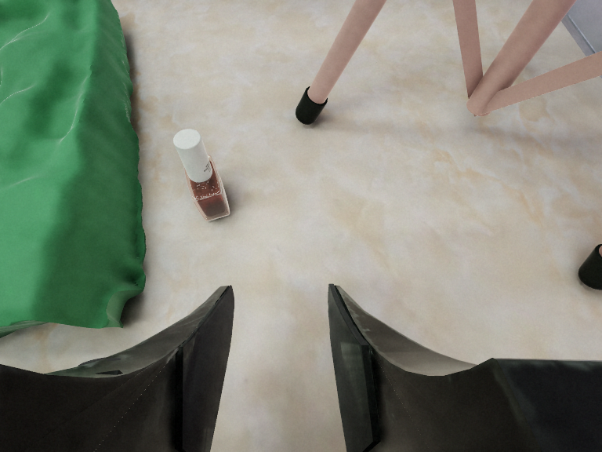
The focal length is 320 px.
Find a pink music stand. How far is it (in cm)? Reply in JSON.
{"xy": [487, 97], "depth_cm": 22.3}
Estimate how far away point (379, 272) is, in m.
0.213
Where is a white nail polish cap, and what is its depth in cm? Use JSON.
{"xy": [195, 154], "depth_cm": 18.3}
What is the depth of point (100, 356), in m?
0.188
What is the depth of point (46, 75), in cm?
22.1
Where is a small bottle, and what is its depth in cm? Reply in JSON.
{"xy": [208, 204], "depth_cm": 20.7}
